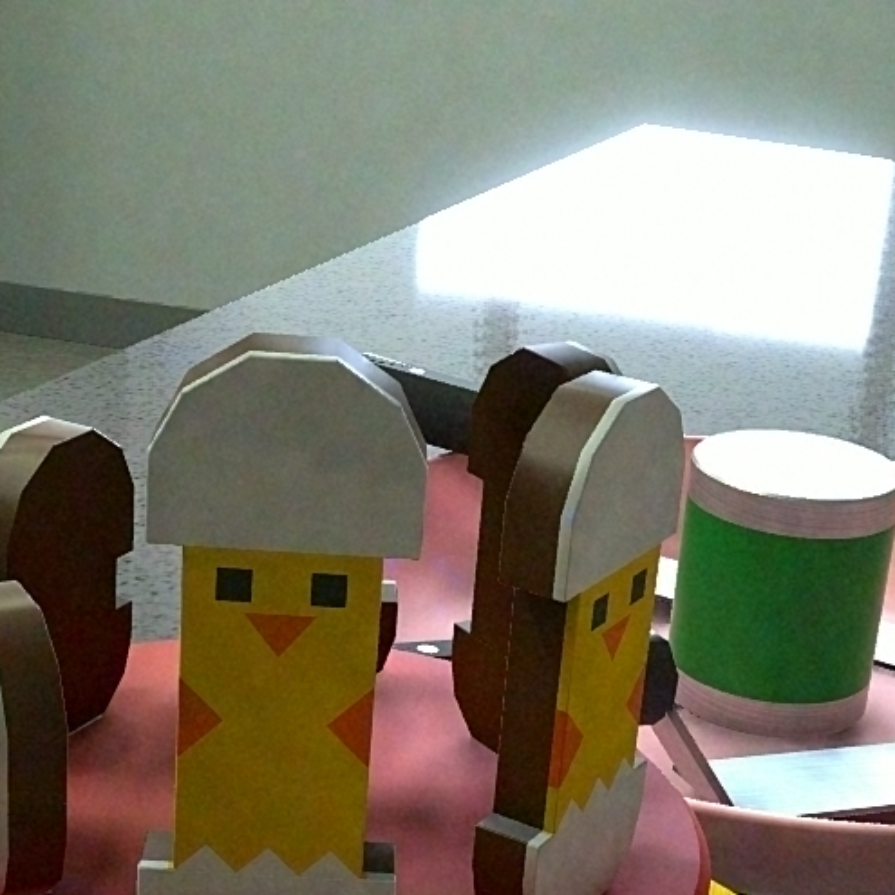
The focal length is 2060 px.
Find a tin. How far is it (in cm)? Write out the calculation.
Pixel: (753, 539)
Edges: (759, 735), (802, 434)
Size in the image = √((802 − 759)² + (735 − 434)²) = 304 px
True size ≈ 7.2 cm
Depth = focal length × true size ÷ size in the image = 2060 × 7.2 ÷ 304 = 48.8 cm
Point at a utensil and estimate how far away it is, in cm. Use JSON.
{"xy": [780, 776], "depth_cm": 44.2}
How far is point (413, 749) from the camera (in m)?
0.266
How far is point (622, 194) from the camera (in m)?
1.069
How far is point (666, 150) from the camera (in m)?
1.196
